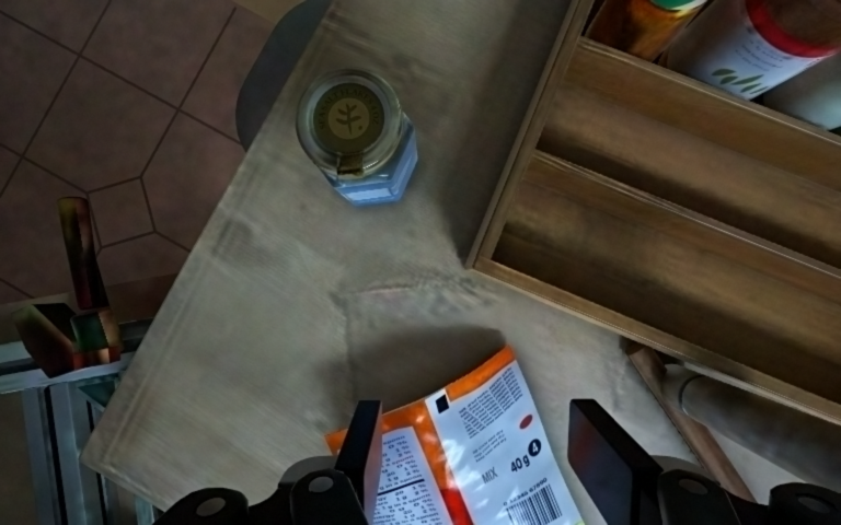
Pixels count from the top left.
Question: Measure how far the slim metallic grinder is from the gripper's fingertips. Tell me briefly.
Answer: 0.131 meters.

Question: What's the lateral misalignment of pixel x=640, y=108 relative to the jaws? Tell me briefly.
Answer: Probably 0.116 meters right.

Question: To aim straight at pixel x=640, y=108, how far up or down in the end effector's frame should the gripper travel? Tell me briefly.
Answer: 0.134 meters up.

Question: Work out where to send the fingers, relative to themselves, to reach pixel x=601, y=251. Answer in a sentence.
Answer: Go 0.095 meters right, 0.047 meters up and 0.118 meters forward.

Question: Where does pixel x=27, y=386 sit laterally compared with the fingertips? Tell me briefly.
Answer: 0.338 meters left.

